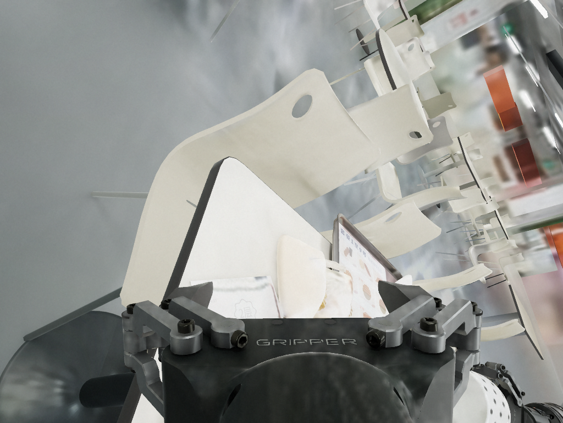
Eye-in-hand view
(1) Please give distance of the surface at x=198, y=342 from the surface at x=271, y=113. I need it in millimeters. Just the number.
Solution: 782
(2) What's the distance between the brown food tray at x=357, y=234 and the surface at x=148, y=316? I need it in millimeters. Just the number.
Solution: 848
(3) How far from the surface at x=265, y=395 is the surface at x=195, y=198? I need it in millimeters. Just the number.
Solution: 946
(4) For the log: distance between the surface at x=342, y=386 and the surface at x=341, y=259? I need it in millimeters. Just the number.
Solution: 779
(5) Is the surface at x=265, y=395 nearer the camera than the brown food tray at x=357, y=234 is? Answer yes or no.
Solution: Yes
(6) Which one is farther, camera-wise: the surface at x=195, y=198 or the surface at x=271, y=113?
Solution: surface at x=195, y=198
(7) The surface at x=342, y=386 nearer to the lens than the surface at x=341, y=259? Answer yes or no.
Solution: Yes
